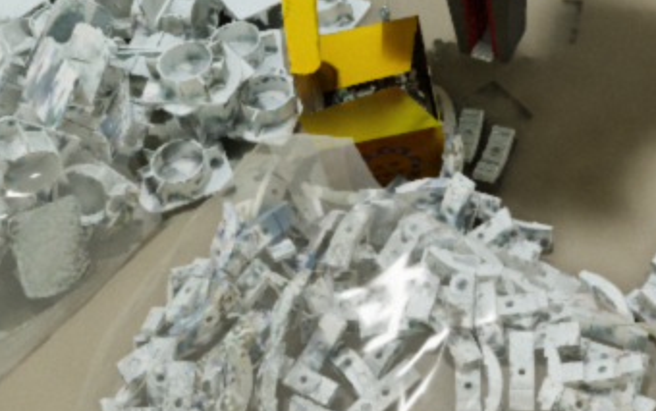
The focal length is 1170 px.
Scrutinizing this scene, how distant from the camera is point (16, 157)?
1.559 feet

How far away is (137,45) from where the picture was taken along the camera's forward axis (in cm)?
56.0

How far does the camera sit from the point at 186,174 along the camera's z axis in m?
0.538

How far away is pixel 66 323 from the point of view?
509 mm

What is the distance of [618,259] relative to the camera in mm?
471

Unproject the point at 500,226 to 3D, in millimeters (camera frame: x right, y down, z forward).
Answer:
(69, 9, 465)

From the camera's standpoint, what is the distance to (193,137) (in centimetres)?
54.9

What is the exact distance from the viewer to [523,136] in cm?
51.8

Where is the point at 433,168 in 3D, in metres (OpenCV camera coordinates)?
(0.044, -0.015, 0.494)

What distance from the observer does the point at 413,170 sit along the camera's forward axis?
494 millimetres

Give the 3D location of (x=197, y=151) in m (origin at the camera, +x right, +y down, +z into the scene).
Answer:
(-0.058, -0.025, 0.539)

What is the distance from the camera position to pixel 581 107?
1.711ft
